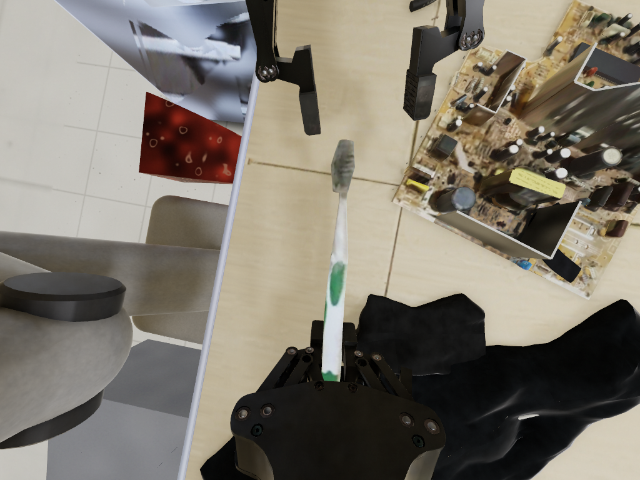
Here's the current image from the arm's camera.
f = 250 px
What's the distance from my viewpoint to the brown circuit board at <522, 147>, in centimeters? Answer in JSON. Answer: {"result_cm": 24.1}
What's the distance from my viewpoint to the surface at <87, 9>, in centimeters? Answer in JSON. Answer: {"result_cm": 59.2}
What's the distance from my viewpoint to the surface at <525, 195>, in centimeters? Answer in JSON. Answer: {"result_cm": 21.2}
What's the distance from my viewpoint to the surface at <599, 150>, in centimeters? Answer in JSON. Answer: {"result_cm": 21.2}
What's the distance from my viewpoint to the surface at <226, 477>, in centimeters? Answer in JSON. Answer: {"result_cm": 24.5}
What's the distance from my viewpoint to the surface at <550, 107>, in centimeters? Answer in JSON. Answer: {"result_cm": 21.2}
